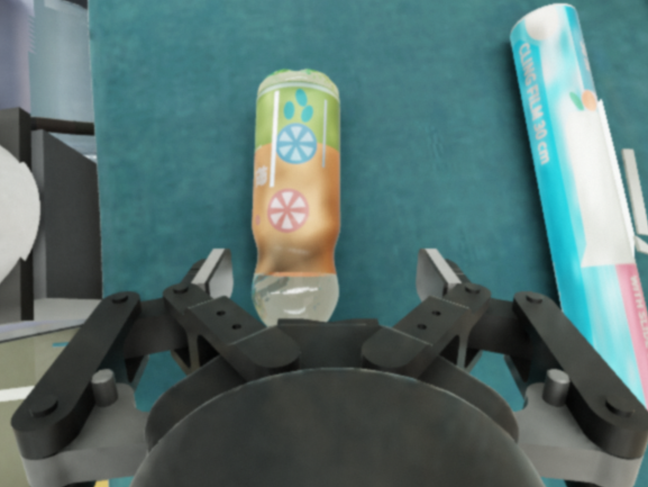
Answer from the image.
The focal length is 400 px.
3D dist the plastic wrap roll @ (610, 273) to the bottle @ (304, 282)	19.4 cm
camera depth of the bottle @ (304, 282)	24.4 cm
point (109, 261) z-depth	30.4 cm
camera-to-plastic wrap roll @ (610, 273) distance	25.7 cm
